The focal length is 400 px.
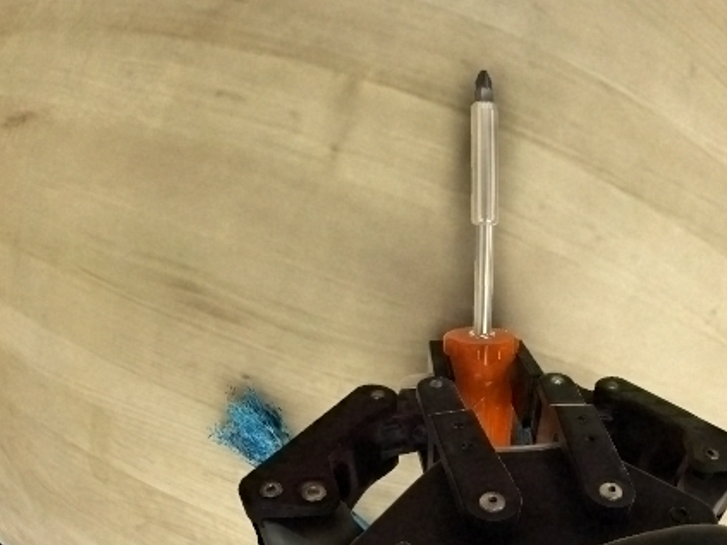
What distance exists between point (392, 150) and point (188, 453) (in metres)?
0.195

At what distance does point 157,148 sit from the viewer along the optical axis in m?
0.165

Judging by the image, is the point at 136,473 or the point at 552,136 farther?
the point at 136,473

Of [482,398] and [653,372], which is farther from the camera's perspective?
[653,372]

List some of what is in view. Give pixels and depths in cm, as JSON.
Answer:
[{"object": "orange screwdriver", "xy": [487, 361], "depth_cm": 13.6}, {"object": "blue rope", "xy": [263, 437], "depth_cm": 17.0}]

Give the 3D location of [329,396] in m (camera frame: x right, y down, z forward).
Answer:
(-0.017, 0.058, 0.182)

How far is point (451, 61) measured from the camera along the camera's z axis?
145 mm

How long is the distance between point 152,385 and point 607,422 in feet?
0.706

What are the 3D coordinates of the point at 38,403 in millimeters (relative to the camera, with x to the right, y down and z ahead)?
(-239, 82, 210)

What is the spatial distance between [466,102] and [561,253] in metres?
0.076

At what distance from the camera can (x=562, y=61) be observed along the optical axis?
139mm

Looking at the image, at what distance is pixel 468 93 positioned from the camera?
0.484 feet

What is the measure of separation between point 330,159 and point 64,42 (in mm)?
182

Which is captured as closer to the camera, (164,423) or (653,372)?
(653,372)

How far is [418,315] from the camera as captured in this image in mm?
169

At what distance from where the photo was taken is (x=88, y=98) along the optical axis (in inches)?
6.41

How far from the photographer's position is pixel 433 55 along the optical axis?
0.478 feet

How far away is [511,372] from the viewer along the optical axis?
14.7 cm
